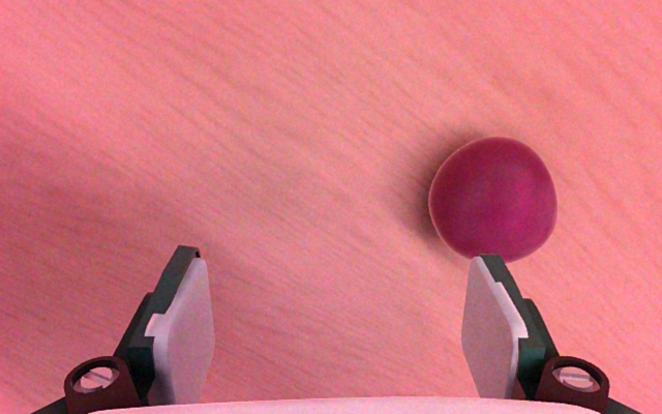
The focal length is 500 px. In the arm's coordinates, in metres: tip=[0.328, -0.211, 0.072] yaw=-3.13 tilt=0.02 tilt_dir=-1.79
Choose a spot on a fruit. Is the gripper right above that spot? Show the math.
Fruit: at (500, 175)
Going straight down, the gripper lands at: (333, 186)
Offset right in the image ≈ 0.063 m
Offset up in the image ≈ 0.022 m
Image right, in the arm's axes = (cos(yaw), sin(yaw)) = (cos(-3.13), sin(-3.13)) = (-1.000, -0.012)
Image up, in the arm's axes = (-sin(yaw), cos(yaw)) = (0.012, -1.000)
Move = offset right × image right + offset up × image up = 0.063 × (-1.000, -0.012) + 0.022 × (0.012, -1.000) = (-0.063, -0.023) m
Goal = tip + move = (0.328, -0.211) + (-0.063, -0.023) = (0.265, -0.234) m
Length of the move = √((-0.063)² + (-0.023)²) = 0.067 m
Lined up (within 0.02 m)? 0.067 ≥ 0.02, so no
